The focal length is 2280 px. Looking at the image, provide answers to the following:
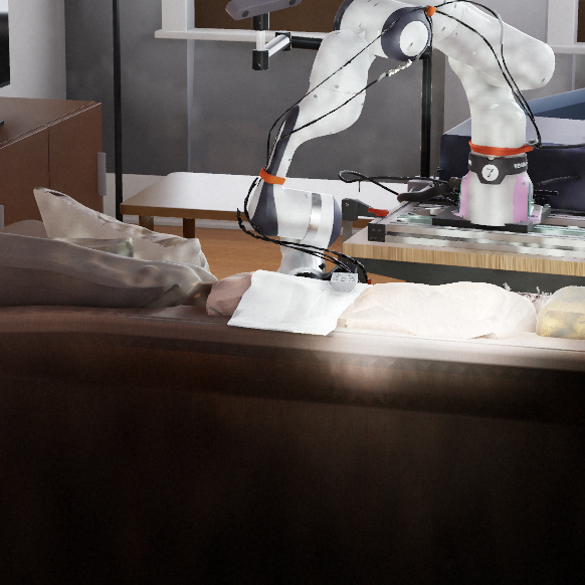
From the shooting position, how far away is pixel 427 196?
4881mm

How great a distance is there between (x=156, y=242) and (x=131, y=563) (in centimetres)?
69.1

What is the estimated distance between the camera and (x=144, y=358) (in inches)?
151.61

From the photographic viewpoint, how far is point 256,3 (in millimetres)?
4600

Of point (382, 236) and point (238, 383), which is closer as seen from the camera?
point (238, 383)

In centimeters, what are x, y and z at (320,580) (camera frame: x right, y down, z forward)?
(4.7, 49.0, 387.6)

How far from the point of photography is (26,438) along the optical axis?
13.054 feet

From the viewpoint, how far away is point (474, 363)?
3.66m

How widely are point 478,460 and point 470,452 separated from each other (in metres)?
0.02

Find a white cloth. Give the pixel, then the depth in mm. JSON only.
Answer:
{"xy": [321, 302], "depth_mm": 3786}

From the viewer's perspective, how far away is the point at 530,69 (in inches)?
179.06

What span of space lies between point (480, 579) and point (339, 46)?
1.13m

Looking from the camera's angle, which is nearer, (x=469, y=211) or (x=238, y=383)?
(x=238, y=383)

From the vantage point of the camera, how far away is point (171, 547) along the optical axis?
3944 millimetres

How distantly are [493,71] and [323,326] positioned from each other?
1039 millimetres

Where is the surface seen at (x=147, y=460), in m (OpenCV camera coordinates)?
(-0.250, 0.290, 3.921)

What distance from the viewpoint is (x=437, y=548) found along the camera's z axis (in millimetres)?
3801

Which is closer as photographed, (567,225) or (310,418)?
(310,418)
